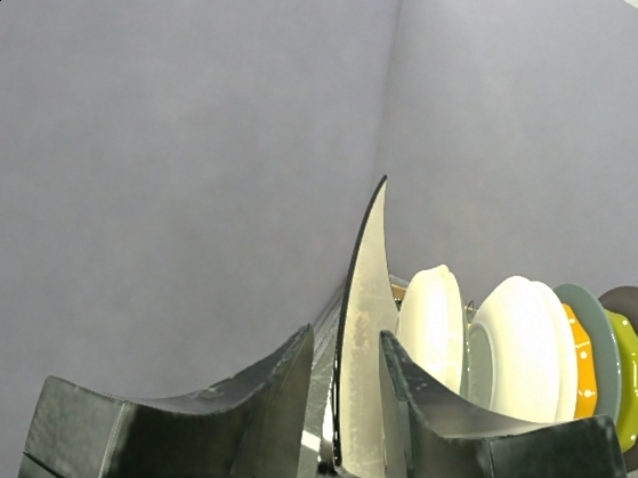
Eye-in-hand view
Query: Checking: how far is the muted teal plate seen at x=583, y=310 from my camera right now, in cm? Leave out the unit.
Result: 19.5
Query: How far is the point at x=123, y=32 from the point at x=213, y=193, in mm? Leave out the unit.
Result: 175
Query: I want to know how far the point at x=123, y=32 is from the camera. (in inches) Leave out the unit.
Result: 5.4
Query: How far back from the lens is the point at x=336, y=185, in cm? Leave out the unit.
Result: 56.6
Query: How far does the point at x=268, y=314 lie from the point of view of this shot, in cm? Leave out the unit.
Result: 50.8
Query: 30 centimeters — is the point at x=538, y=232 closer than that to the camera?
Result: no
